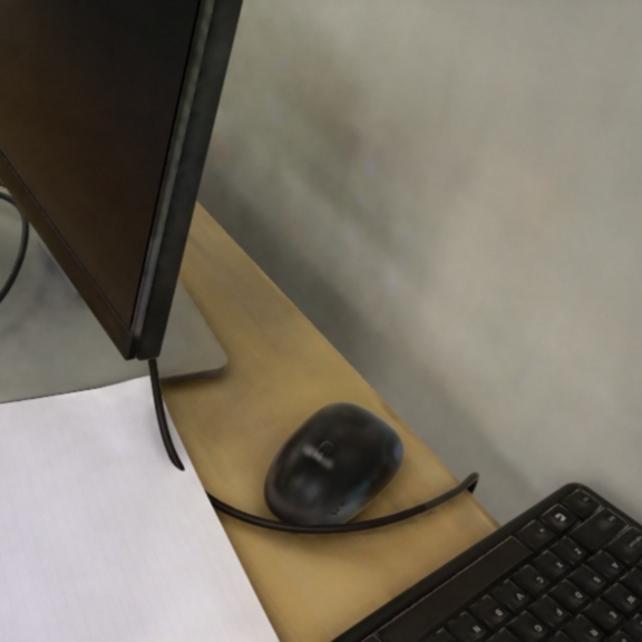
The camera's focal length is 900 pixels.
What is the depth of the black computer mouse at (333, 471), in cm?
53.1
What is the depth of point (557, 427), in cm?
61.4
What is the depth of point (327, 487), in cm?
51.0
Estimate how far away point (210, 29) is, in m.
0.277
